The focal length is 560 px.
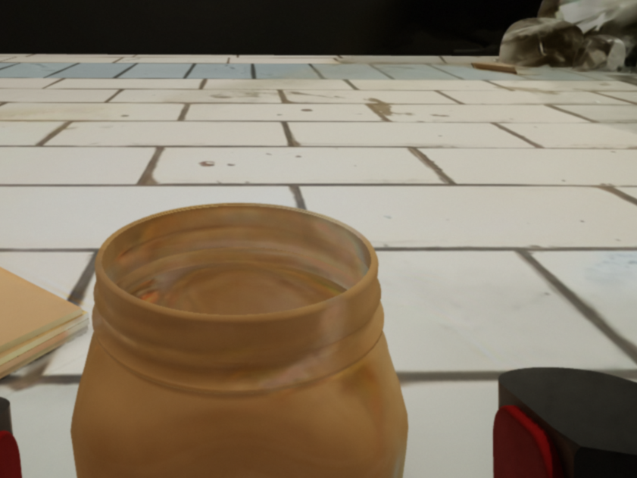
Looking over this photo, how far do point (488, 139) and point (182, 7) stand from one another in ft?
3.45

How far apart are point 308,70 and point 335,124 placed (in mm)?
557

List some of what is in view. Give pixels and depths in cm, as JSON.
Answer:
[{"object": "orange-brown jar", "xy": [198, 434], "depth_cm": 9.7}]

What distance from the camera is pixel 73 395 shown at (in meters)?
0.21

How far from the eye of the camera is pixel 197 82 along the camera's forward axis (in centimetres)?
101.4

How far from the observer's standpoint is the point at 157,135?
630mm

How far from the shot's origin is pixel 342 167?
0.54 m

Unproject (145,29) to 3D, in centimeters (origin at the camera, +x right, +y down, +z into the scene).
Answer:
(-44.5, -53.5, 144.3)

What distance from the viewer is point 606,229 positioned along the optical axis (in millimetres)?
411

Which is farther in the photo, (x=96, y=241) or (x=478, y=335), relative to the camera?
(x=96, y=241)

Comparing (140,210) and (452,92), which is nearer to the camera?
(140,210)

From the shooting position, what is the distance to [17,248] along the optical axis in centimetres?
33.6

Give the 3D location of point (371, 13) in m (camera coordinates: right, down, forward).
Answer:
(0.130, -0.574, 1.503)

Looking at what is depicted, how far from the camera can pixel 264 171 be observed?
512 mm

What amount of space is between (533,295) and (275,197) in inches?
8.25

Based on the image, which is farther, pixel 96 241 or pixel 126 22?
pixel 126 22

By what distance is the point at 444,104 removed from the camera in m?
0.87

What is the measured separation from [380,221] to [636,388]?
0.968 ft
